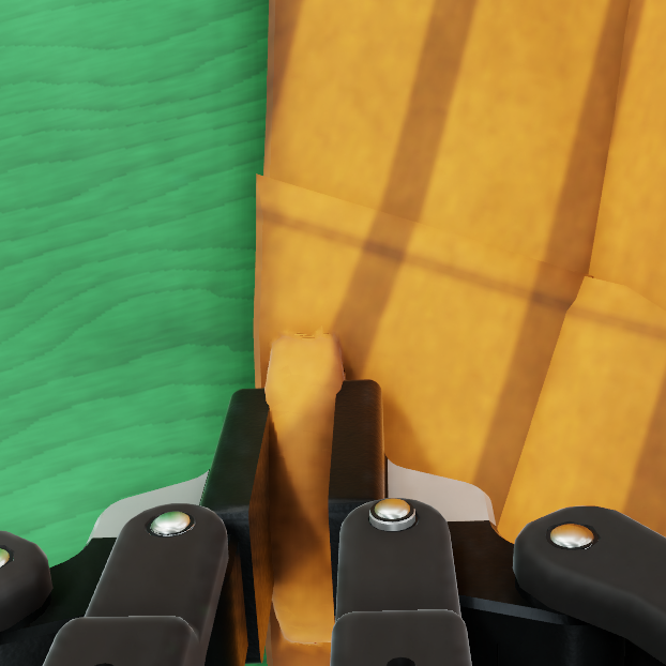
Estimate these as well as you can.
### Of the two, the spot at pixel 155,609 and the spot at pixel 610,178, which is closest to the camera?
spot at pixel 155,609

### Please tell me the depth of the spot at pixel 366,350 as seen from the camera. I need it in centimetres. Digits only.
16.9

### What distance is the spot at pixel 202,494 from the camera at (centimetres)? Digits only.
13.7

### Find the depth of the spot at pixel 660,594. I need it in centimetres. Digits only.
10.5

